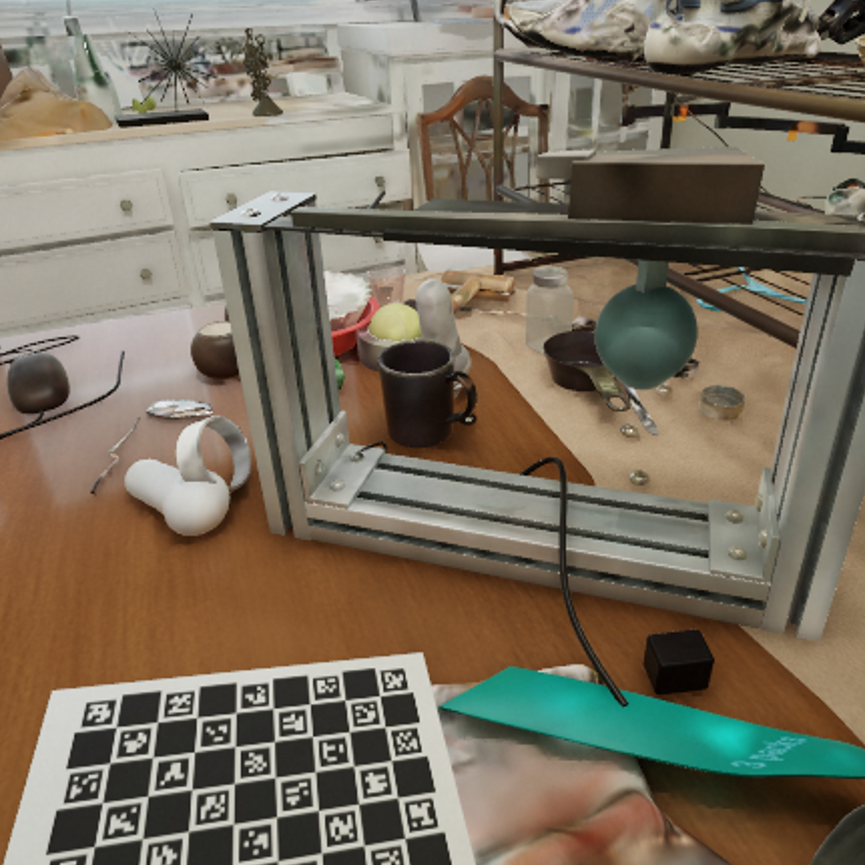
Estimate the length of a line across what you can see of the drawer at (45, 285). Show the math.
True span ≈ 18.9 cm
Endpoints: (39, 251), (52, 320)
Span in the image = √((52 - 39)² + (320 - 251)²) = 70 px
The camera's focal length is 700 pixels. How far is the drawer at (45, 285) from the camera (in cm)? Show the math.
Depth = focal length × true span / span in the image = 700 × 18.9 / 70 = 189.0 cm
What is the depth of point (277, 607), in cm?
51.2
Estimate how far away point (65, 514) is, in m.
0.61
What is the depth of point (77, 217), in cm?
180.1
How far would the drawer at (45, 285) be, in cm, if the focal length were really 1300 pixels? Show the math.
Depth = focal length × true span / span in the image = 1300 × 18.9 / 70 = 351.0 cm
